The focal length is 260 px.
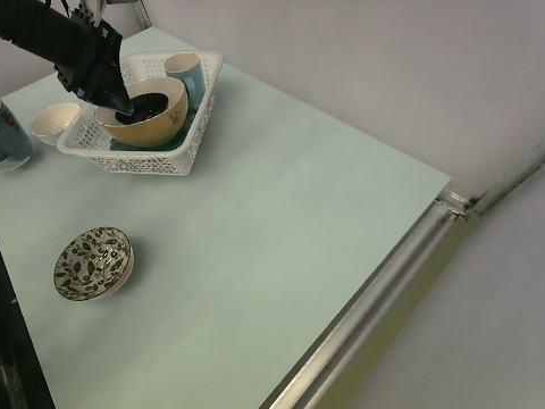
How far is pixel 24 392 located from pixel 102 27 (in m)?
0.51

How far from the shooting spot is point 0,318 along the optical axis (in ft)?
1.29

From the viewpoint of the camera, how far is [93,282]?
0.40 metres

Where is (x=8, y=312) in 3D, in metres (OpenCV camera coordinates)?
(-0.456, 0.187, 0.404)

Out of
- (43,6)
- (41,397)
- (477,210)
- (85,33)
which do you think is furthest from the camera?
(477,210)

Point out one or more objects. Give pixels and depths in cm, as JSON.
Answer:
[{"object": "white plastic basket", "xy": [137, 68], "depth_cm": 63.8}]

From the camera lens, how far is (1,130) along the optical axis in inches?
13.56

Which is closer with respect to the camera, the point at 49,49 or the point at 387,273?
the point at 49,49

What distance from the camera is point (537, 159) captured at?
382 millimetres

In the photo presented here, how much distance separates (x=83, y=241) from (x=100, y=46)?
0.29 meters

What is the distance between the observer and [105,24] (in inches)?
11.93

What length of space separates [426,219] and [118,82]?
547 mm

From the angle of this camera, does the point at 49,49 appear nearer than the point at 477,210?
Yes

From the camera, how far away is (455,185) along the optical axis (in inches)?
20.47

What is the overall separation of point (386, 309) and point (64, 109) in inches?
32.21

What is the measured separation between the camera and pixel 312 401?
34.2cm

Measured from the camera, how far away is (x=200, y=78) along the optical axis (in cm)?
58.1

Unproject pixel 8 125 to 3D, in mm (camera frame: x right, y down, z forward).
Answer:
(-397, -118, 351)
